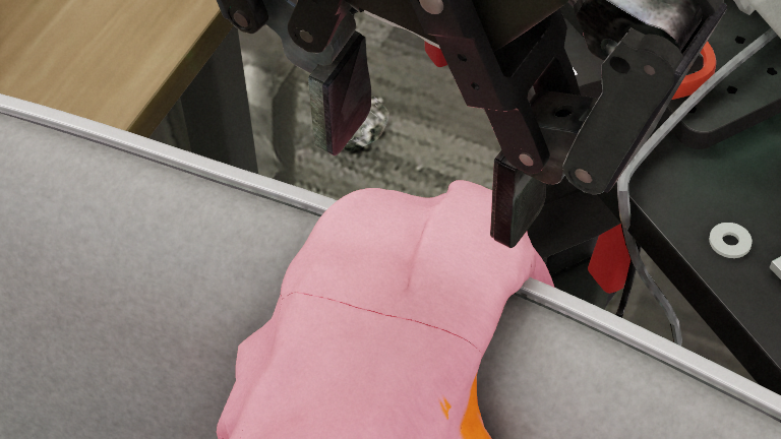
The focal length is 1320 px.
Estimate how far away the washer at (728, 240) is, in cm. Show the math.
True size ≈ 1.9 cm
Endpoints: (709, 240), (751, 240)
Size in pixels = 751 - 709 = 42 px
Distance from the camera = focal length * true size / size in pixels = 1320 * 1.9 / 42 = 59.7 cm
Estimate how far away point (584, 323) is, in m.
0.436
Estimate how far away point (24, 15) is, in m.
0.999
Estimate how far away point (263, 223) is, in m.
0.458
